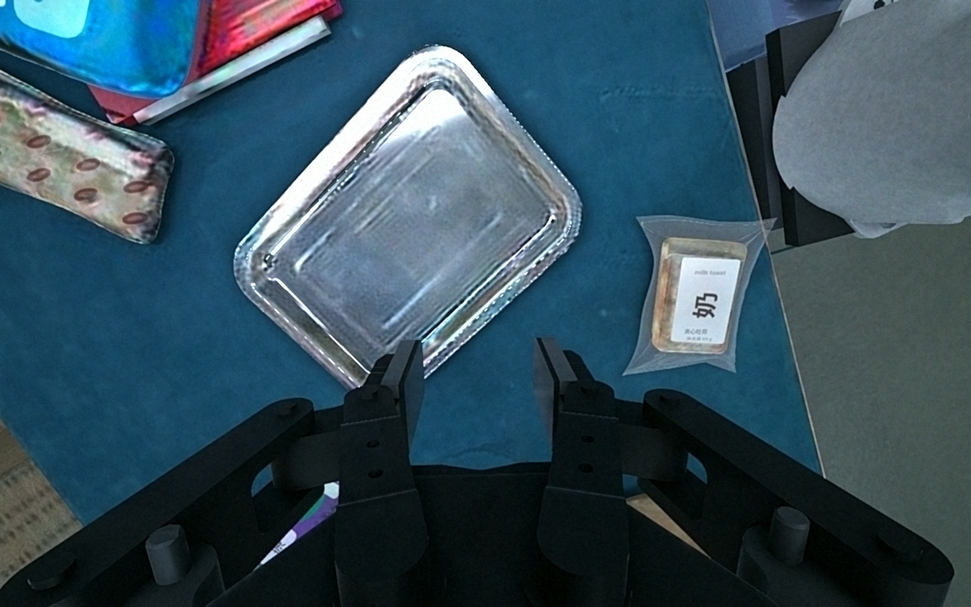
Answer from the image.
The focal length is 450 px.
Question: For alignment with the bagged bread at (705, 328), what lateral step should the arm take?
Answer: right 18.8 cm

Question: The surface at (361, 182): how do the jaws need to move on all three axes to get there?
Answer: left 9.5 cm; up 5.6 cm; forward 24.8 cm

Question: What forward advance puts the fingertips level with the packet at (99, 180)?
Answer: 22.8 cm

Question: From where the fingers are now, what move reaches the surface at (879, 161)? Give all three directions.
Answer: right 26.1 cm; up 7.2 cm; forward 15.8 cm

Question: Gripper needs to face the packet. What's the shift across and up/down?
Answer: left 29.4 cm; up 5.8 cm

Question: Looking down from my wrist, is the silver tray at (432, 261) off to my left?
Answer: yes

Question: Along the direction of approach, how far does the bagged bread lie ahead of the tips?
Answer: 20.2 cm

Question: what's the side-to-side gap from the fingers to the surface at (529, 252)
Answer: right 4.5 cm

